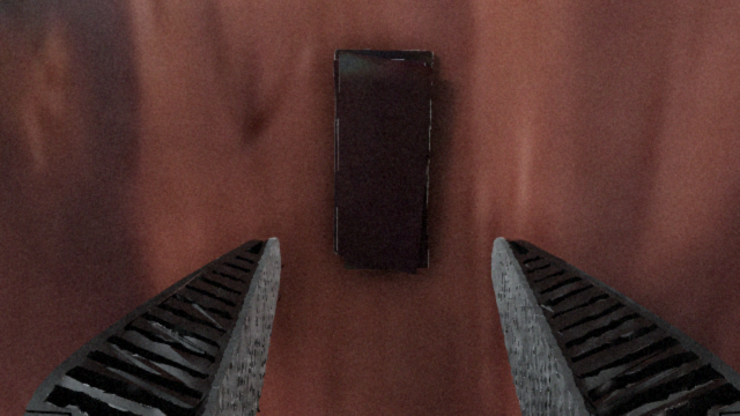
true width of the dark rectangular block located at (379, 186) ... 2.3 centimetres
longest side of the dark rectangular block located at (379, 186) ... 5.4 centimetres
